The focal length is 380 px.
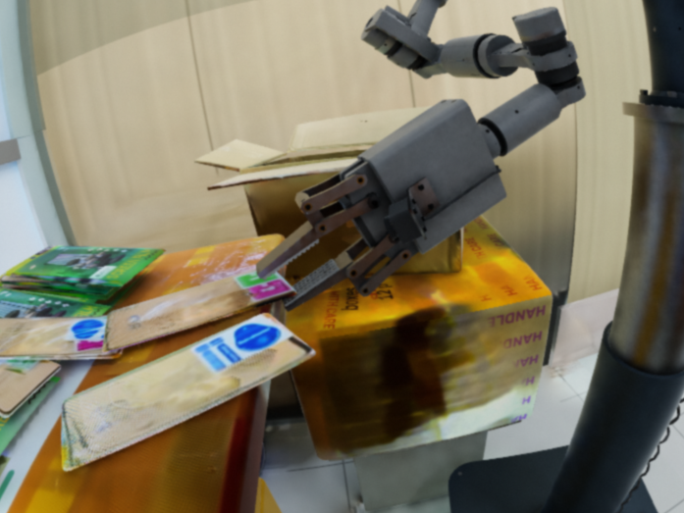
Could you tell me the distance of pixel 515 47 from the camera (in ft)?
1.097

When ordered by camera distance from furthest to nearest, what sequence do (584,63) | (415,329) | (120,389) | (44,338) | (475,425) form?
(584,63) > (475,425) > (415,329) > (44,338) > (120,389)

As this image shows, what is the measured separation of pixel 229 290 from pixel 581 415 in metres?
0.557

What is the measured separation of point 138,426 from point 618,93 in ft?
5.277

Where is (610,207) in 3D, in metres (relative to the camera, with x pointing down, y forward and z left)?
(-0.196, 1.230, -1.059)

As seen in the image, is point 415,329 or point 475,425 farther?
point 475,425

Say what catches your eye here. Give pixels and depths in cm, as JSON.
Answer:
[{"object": "green package", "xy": [96, 265], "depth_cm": 34.1}, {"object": "beige rectangular package", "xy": [192, 367], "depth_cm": 22.2}]

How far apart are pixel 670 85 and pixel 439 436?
2.126ft

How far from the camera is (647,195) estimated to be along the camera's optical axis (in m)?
0.316

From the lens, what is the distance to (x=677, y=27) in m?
0.224

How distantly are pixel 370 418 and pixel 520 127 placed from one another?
1.642ft

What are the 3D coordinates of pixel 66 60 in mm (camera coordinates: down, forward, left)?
(-615, 854, 858)

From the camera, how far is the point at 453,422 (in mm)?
615

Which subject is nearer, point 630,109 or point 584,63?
point 630,109

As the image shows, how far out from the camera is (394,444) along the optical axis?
627 millimetres

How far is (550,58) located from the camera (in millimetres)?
276

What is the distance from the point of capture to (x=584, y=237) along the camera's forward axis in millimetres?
1265

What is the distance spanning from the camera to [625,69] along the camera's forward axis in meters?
1.027
